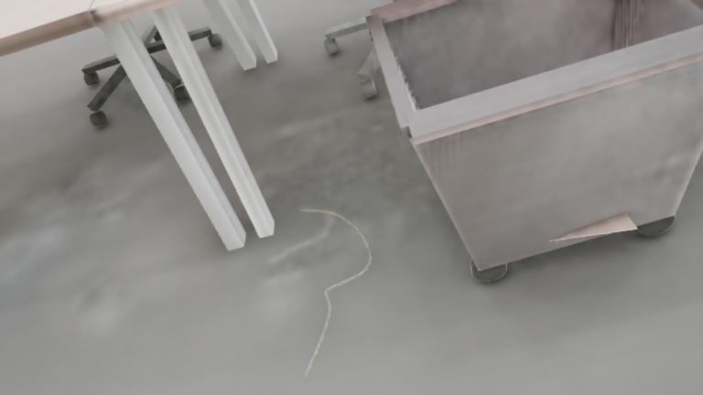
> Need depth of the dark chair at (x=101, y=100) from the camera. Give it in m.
approximately 2.45 m
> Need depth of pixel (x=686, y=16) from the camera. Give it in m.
approximately 1.14 m
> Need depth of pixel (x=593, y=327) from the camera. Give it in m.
approximately 1.34 m
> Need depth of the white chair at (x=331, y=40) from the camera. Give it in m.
approximately 2.33 m
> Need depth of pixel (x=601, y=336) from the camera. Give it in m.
approximately 1.32 m
